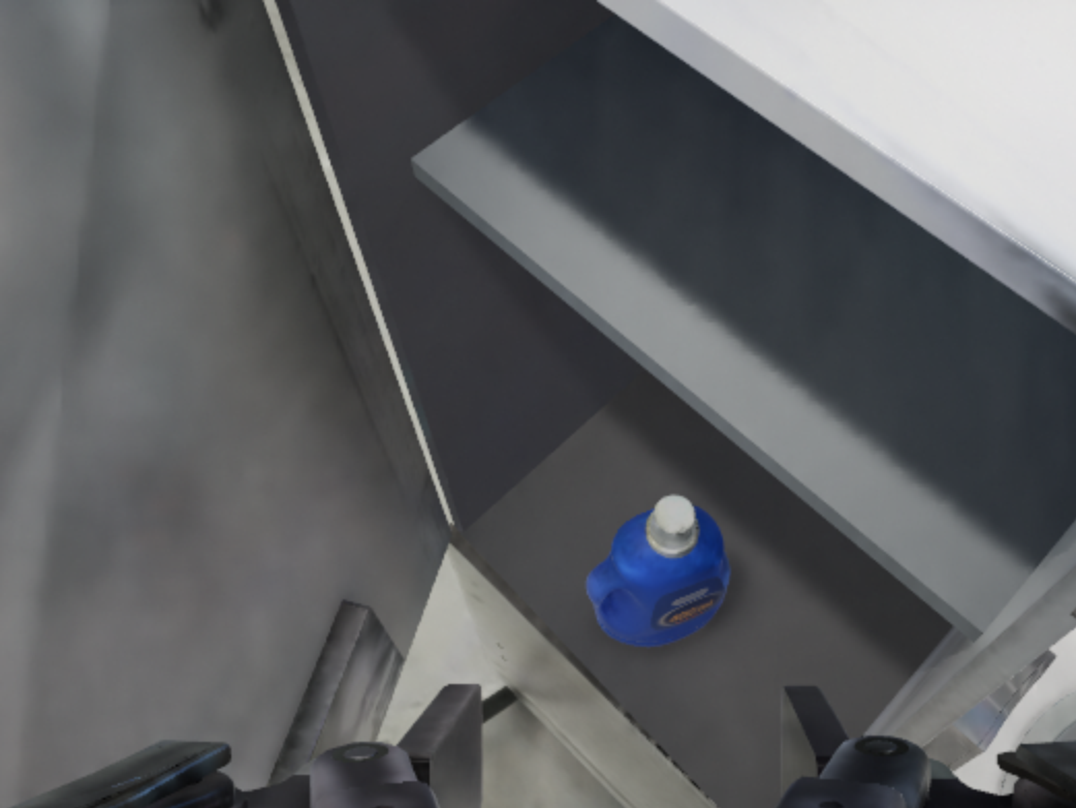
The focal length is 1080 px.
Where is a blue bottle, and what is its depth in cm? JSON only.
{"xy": [676, 587], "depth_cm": 51.7}
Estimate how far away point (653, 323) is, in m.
0.337
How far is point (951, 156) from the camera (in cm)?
15.9
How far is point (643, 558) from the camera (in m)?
0.506
